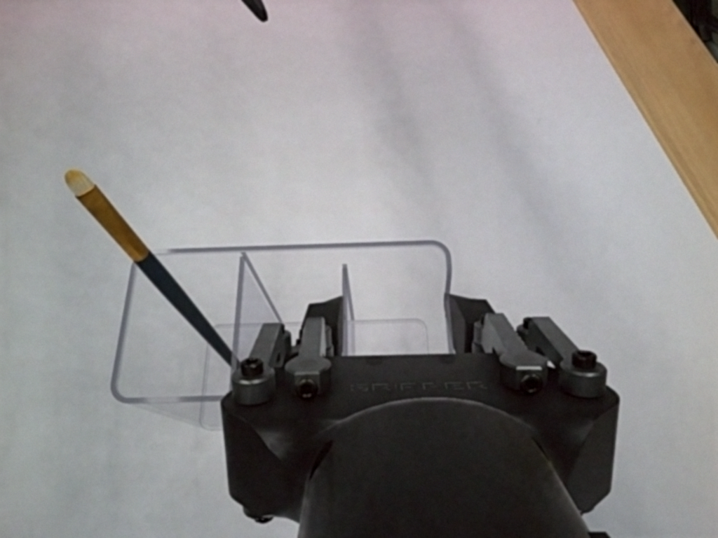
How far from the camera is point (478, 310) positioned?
186 mm

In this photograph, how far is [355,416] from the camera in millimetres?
96

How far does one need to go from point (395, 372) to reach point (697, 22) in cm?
148.4

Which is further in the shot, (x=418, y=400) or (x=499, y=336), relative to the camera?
(x=499, y=336)

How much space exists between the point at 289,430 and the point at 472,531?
0.06 m

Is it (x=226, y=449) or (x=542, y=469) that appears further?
(x=226, y=449)

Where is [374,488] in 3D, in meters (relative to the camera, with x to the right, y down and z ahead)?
(0.002, 0.031, 0.072)

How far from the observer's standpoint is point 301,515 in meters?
0.09

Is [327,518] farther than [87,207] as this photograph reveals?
No

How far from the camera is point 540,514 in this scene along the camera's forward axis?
0.07 meters

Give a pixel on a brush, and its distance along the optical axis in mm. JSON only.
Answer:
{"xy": [190, 312], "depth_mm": 230}

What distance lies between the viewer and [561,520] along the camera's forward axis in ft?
0.22

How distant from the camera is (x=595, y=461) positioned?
0.11m

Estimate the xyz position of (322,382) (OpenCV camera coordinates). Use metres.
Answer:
(-0.009, 0.027, 0.121)

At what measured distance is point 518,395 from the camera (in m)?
0.12

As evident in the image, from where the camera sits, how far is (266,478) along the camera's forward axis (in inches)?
4.36

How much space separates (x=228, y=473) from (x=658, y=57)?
1.577 ft
